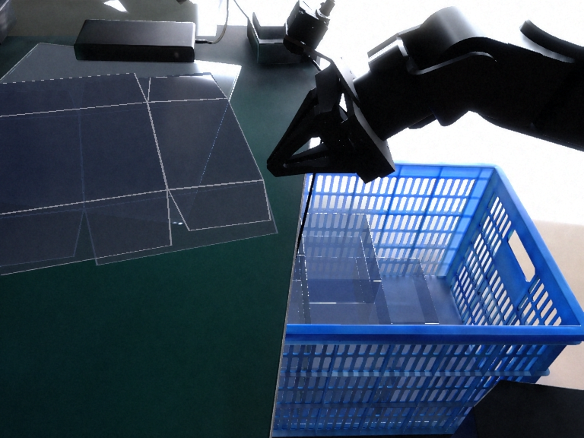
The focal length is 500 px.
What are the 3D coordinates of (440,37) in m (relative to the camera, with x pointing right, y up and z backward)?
(0.108, 0.132, -0.367)

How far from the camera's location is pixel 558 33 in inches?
14.55

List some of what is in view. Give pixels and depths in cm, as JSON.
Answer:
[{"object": "blue plastic crate", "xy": [555, 338], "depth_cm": 83.7}, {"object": "flat panel", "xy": [77, 190], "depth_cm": 46.8}]

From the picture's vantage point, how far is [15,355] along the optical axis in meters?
0.359

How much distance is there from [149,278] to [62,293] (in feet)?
0.220

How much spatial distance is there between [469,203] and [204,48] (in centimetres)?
78.2

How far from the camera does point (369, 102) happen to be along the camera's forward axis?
390 millimetres

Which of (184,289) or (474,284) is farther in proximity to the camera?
(474,284)

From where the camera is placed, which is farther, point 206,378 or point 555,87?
point 555,87

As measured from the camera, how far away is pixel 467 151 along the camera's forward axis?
6.213 ft

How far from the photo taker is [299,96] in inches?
25.50

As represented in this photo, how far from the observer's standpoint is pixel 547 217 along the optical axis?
5.437 ft

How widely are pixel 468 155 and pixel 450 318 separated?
78.9 cm

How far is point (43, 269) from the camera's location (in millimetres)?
416

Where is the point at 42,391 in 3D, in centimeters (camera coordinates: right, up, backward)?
(-16.9, -11.7, -34.2)

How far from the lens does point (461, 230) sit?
4.246 feet

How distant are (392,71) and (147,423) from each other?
11.92 inches
